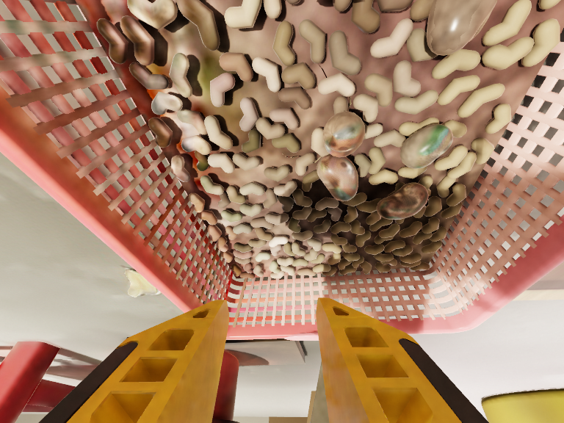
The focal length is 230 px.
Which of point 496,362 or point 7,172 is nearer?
point 7,172

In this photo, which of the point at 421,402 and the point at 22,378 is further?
the point at 22,378

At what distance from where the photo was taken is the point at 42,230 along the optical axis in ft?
0.774

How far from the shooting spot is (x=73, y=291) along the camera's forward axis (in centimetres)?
33.7

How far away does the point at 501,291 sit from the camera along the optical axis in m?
0.162

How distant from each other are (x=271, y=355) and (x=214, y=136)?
516 mm

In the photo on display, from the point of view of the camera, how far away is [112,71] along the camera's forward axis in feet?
0.383

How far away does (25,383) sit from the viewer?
1.608 feet

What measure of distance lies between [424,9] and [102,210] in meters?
0.171

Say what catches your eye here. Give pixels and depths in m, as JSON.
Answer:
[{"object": "red plastic basket", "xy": [75, 186], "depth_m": 0.100}, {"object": "glossy bean", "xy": [335, 171], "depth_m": 0.135}]

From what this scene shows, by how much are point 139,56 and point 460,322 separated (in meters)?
0.307

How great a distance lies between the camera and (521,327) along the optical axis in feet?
1.376

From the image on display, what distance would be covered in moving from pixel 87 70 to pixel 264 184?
11.0 centimetres

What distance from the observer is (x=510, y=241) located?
0.489 ft

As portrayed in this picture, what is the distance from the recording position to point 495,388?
89.3 centimetres

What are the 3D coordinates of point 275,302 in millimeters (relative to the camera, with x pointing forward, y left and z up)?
(247, 8, -100)

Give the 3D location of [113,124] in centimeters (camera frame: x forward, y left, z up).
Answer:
(11.8, 8.8, 4.5)

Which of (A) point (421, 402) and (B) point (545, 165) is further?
(B) point (545, 165)
